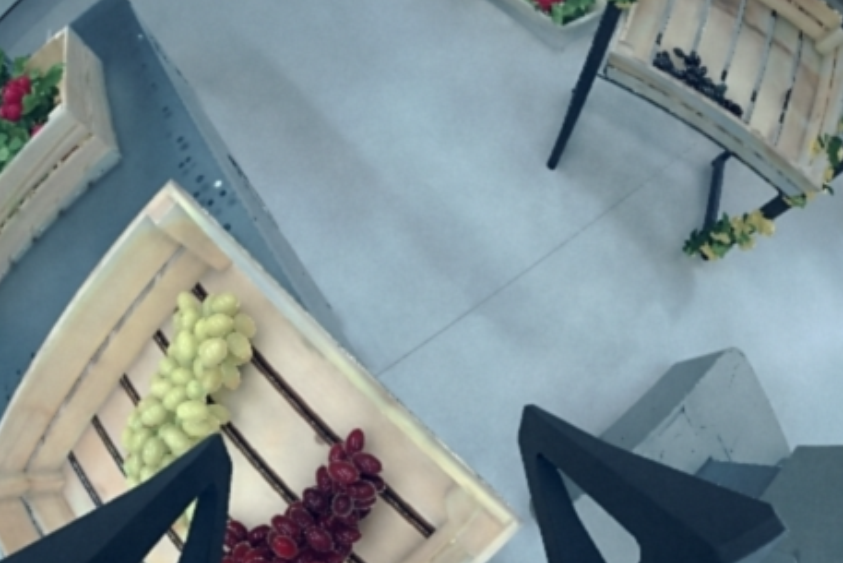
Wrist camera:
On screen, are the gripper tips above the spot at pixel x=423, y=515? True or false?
True
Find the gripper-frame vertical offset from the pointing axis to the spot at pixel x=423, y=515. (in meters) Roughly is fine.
Down 0.23 meters
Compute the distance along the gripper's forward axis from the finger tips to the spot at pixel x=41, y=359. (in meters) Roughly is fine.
0.17 meters
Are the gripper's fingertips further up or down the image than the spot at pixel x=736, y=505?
Up
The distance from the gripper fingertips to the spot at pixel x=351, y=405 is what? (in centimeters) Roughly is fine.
26 centimeters
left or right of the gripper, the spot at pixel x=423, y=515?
Right
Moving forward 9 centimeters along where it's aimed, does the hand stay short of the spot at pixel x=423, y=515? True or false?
True
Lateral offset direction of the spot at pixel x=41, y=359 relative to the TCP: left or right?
Left
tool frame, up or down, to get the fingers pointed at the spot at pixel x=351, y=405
Down
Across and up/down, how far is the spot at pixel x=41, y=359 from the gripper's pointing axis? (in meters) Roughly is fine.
Left 0.31 meters / down 0.08 meters
